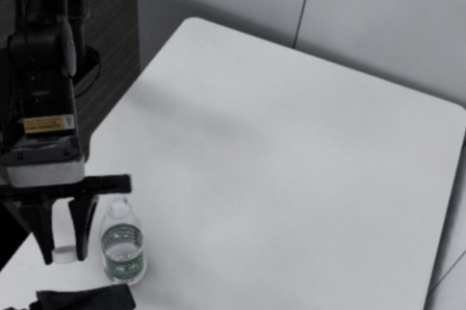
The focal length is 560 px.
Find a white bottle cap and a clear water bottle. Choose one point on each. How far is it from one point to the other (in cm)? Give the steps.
White bottle cap: pixel (58, 256), depth: about 62.7 cm
Clear water bottle: pixel (121, 225), depth: about 70.7 cm
Difference across the image: about 6.6 cm
Depth difference = 70.7 - 62.7 = 8.0 cm
Distance = sqrt(difference across the image^2 + depth difference^2) = sqrt(6.6^2 + 8.0^2) = 10.4 cm
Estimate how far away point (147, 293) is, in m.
0.81
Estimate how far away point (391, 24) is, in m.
1.06
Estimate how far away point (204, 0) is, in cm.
124.8
